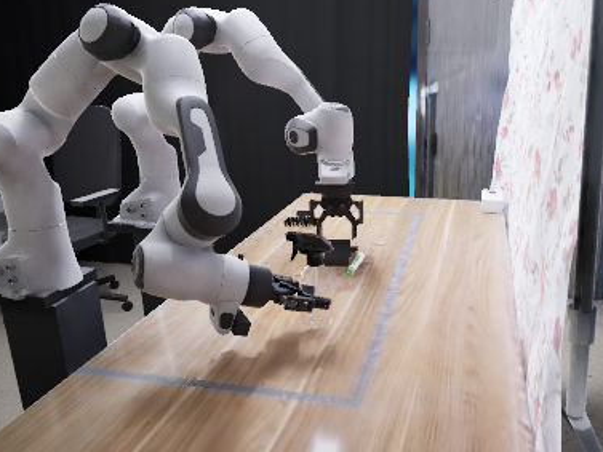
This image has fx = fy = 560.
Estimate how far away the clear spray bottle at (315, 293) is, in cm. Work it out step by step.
Physical size: about 12.0 cm
Opposite edges: (315, 266), (315, 329)
Apparent size = 329 - 266 = 63 px
Depth = focal length * physical size / apparent size = 560 * 12.0 / 63 = 106.7 cm
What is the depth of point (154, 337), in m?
1.054
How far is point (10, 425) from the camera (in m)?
0.809
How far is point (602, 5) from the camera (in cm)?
47.4
